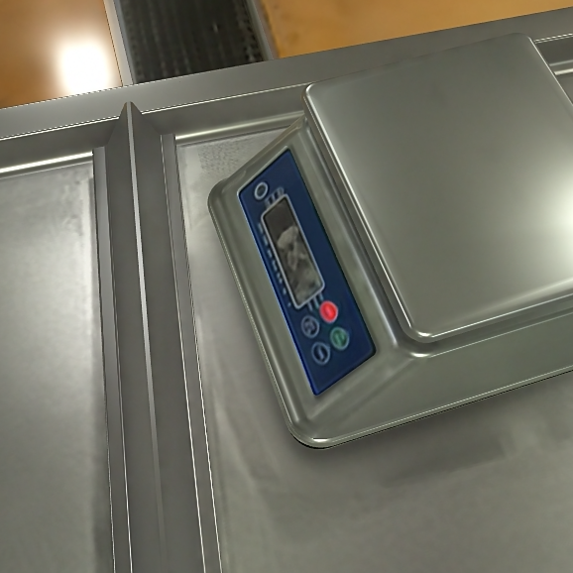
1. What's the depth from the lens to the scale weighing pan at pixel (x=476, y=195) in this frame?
65.0 cm
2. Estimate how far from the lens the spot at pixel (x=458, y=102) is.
69.3 cm
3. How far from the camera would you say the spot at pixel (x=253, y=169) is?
75.0 cm
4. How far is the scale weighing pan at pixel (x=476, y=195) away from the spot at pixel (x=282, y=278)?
15.4 cm
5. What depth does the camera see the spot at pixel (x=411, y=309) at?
60.8 cm
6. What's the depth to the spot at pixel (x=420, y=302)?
61.0 cm
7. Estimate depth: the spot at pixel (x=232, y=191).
76.1 cm
